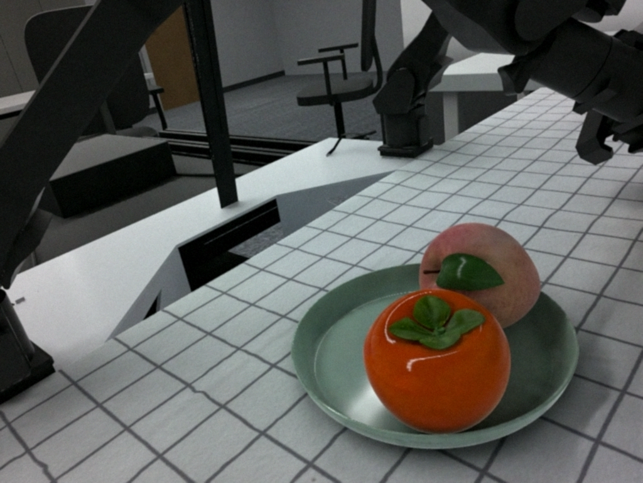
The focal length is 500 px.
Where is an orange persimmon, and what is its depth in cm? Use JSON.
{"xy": [449, 390], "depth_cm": 24.5}
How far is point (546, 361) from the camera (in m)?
0.317
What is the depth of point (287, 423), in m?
0.308
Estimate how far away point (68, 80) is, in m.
0.318
